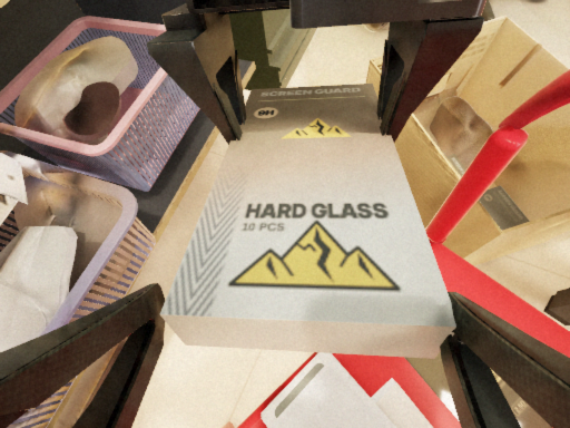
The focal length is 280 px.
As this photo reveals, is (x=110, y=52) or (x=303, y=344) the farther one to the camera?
(x=110, y=52)

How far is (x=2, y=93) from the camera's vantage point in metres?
0.47

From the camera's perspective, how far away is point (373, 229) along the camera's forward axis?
11.1 centimetres

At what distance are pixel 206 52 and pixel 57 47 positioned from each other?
594 millimetres

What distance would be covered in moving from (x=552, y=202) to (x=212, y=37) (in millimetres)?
679

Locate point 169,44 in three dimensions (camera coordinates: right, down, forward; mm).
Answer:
(-48, -70, 118)

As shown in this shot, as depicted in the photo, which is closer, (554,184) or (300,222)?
(300,222)

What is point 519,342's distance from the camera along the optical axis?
6.3cm

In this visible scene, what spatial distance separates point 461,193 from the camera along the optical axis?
0.26 m

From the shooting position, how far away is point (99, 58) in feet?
1.64

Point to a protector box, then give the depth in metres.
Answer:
(291,192), 0.130 metres

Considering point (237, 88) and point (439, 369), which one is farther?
point (439, 369)

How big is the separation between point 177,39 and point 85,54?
0.53 m

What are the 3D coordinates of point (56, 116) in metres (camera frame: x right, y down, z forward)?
(-0.370, -0.158, 0.461)

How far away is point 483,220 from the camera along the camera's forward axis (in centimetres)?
37.0

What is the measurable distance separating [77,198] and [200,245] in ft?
1.40

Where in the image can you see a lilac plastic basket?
(56, 174)

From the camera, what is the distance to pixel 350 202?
12.2cm

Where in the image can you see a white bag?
(50,246)

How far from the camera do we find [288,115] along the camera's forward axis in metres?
0.18
